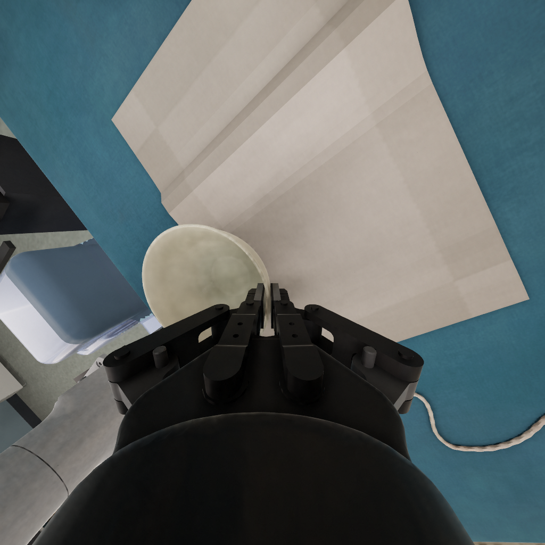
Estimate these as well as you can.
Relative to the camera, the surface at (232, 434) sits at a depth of one inch.
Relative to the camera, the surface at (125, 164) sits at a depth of ten inches.
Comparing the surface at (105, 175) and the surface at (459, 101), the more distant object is the surface at (105, 175).
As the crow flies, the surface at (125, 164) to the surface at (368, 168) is twelve inches.
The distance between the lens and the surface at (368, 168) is seven inches.
